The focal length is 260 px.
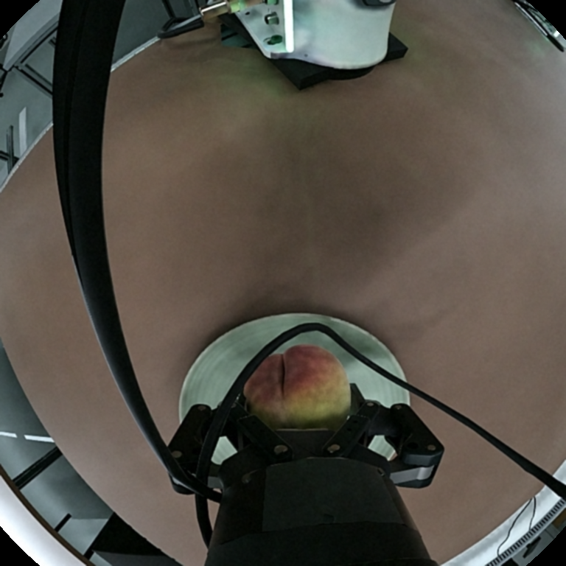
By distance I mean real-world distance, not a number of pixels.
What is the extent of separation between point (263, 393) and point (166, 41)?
46.1 centimetres

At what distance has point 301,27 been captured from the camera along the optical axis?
161 mm

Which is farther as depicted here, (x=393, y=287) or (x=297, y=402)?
(x=393, y=287)

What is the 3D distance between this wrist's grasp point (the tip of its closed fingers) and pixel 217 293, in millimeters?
114

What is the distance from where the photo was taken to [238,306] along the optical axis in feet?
0.790

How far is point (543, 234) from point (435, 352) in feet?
0.863

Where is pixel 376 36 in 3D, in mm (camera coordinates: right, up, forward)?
(96, 254, 165)

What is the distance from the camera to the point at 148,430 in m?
0.047

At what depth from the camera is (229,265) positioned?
24.0cm

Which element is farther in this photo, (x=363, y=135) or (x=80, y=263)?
(x=363, y=135)

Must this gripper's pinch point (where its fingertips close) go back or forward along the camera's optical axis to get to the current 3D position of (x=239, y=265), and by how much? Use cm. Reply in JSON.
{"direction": "forward", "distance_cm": 3.5}

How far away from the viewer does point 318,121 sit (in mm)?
234

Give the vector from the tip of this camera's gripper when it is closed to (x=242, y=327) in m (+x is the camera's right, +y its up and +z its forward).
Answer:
(-0.045, 0.052, 0.004)

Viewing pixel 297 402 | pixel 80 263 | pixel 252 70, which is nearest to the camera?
pixel 80 263

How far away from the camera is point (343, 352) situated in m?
0.233

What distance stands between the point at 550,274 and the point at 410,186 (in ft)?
0.923

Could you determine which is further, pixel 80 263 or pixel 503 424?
pixel 503 424

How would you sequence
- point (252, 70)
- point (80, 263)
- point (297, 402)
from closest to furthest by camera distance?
1. point (80, 263)
2. point (297, 402)
3. point (252, 70)

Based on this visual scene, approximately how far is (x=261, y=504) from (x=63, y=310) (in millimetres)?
334

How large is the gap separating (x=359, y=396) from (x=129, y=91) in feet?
1.417

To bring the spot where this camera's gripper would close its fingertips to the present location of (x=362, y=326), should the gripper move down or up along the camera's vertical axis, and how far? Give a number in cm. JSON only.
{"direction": "up", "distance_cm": 4.6}

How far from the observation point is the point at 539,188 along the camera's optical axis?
232 millimetres

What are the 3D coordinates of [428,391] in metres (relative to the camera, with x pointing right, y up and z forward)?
(0.166, -0.124, 0.242)

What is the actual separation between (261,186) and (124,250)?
16.1 cm

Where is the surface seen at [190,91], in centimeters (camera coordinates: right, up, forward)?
(-11.1, 22.9, 23.3)

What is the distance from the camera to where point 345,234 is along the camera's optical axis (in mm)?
238

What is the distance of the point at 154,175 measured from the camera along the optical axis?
0.778 ft
